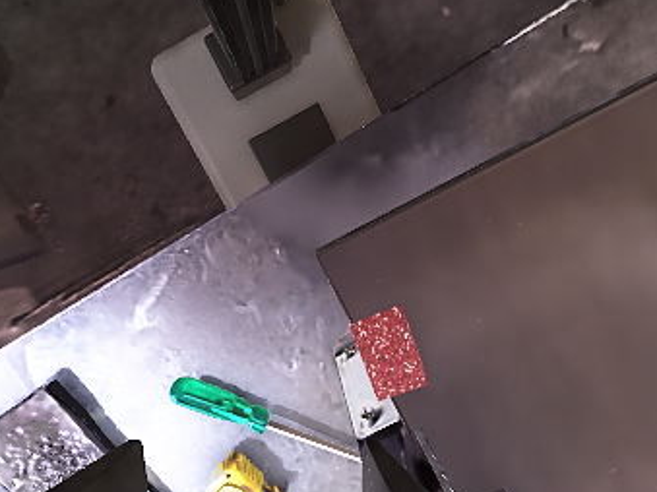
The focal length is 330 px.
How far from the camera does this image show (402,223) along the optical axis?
156 millimetres

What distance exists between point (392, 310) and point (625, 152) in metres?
0.123

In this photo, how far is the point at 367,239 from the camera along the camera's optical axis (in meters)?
0.155

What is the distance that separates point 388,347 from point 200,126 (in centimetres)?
81.8

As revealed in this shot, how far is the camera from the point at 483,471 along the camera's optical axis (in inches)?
7.17

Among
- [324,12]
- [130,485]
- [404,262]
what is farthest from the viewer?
[324,12]

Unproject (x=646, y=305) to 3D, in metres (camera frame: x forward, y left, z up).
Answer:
(0.175, -0.151, -0.029)

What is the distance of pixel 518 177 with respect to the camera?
0.158m

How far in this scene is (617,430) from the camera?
0.610 feet

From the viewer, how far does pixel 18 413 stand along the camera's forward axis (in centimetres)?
27.6

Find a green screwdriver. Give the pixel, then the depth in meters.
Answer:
[194,399], 0.279 meters

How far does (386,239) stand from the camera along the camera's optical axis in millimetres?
156

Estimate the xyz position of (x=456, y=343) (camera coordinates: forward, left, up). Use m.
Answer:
(0.168, -0.061, -0.048)

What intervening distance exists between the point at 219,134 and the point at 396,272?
2.578 ft

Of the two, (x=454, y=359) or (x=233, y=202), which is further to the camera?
(x=233, y=202)

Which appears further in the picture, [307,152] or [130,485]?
[307,152]

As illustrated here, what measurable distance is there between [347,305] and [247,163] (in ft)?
2.470

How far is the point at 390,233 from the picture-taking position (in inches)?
6.13
